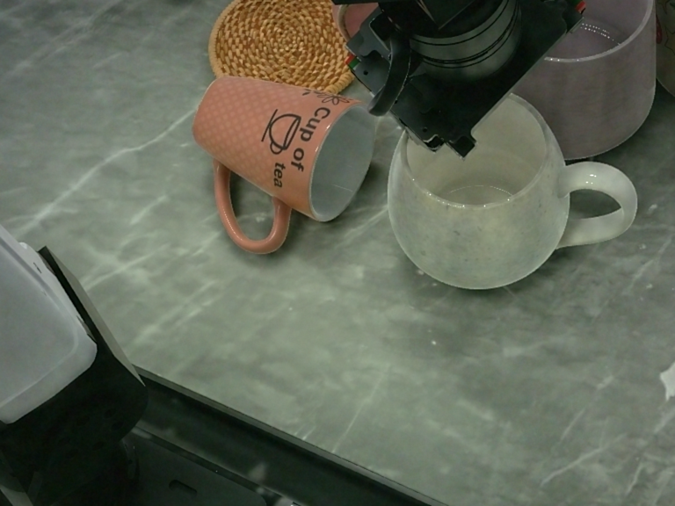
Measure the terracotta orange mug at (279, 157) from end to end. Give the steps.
Physical size: about 9.5 cm
Edges: (262, 253), (292, 85)
Size in pixels = sqrt((292 - 262)^2 + (253 - 85)^2) = 171 px
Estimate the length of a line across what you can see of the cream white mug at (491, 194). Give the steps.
Physical size: about 10.7 cm
Edges: (393, 229), (587, 161)
Size in pixels = sqrt((587 - 393)^2 + (229 - 161)^2) = 206 px
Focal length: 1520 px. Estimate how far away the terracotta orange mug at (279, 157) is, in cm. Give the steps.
Depth = focal length * physical size / size in pixels = 1520 * 9.5 / 171 = 84.4 cm
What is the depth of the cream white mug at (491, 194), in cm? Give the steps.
Depth = focal length * physical size / size in pixels = 1520 * 10.7 / 206 = 79.0 cm
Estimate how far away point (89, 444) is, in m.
0.672
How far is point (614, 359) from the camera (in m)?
0.804
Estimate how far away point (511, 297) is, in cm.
82.9
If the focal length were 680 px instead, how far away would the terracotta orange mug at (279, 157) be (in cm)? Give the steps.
Depth = focal length * physical size / size in pixels = 680 * 9.5 / 171 = 37.8 cm
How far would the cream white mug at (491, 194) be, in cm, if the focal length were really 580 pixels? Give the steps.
Depth = focal length * physical size / size in pixels = 580 * 10.7 / 206 = 30.1 cm
